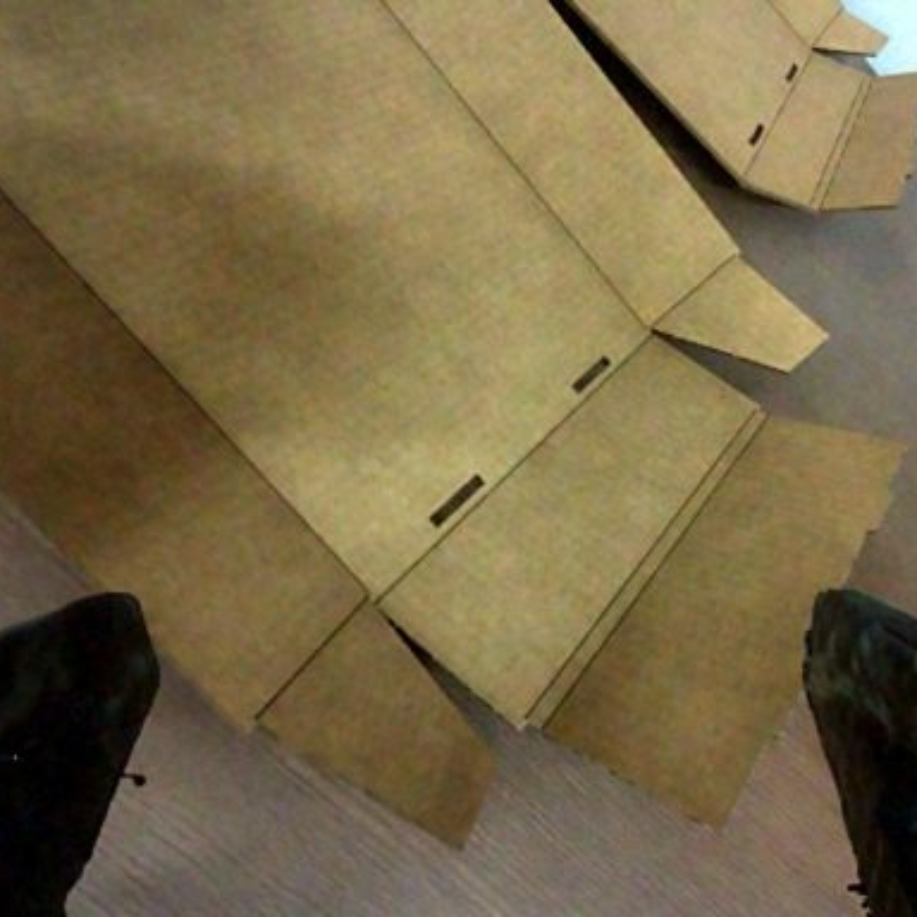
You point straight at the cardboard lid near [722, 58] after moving 116mm right and 113mm up.
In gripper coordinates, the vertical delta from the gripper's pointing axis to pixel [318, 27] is 104mm up.
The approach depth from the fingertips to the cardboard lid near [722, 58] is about 394mm.
